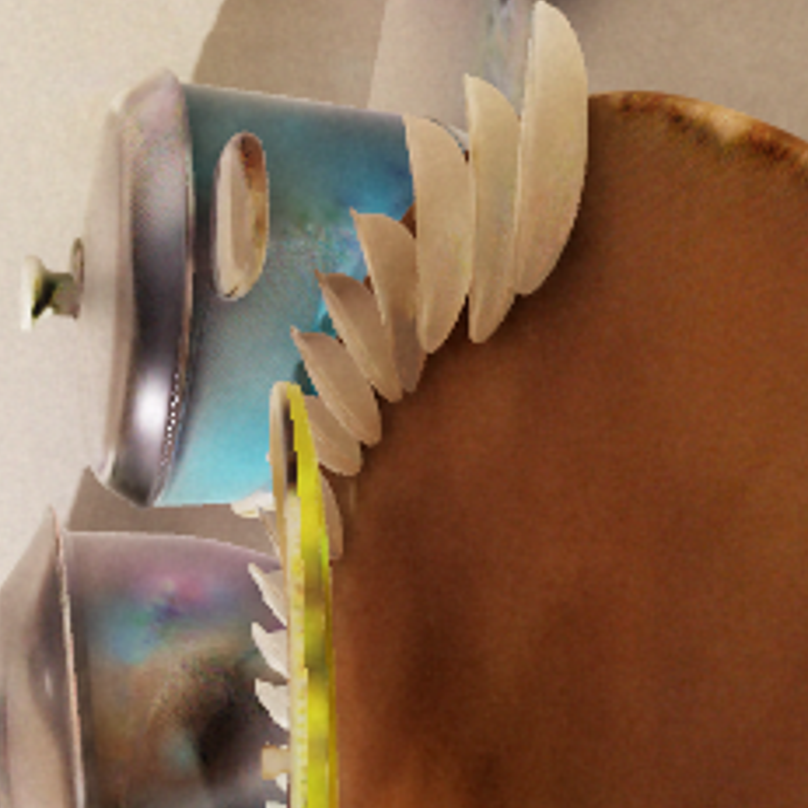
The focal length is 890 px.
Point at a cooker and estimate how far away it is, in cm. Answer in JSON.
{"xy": [120, 362], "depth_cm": 40.3}
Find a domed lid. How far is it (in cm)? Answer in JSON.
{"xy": [33, 760], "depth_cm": 47.6}
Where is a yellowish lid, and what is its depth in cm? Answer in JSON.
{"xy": [306, 764], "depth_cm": 13.6}
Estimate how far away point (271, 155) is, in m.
0.43
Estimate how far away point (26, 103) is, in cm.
62.3
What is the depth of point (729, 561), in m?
0.17
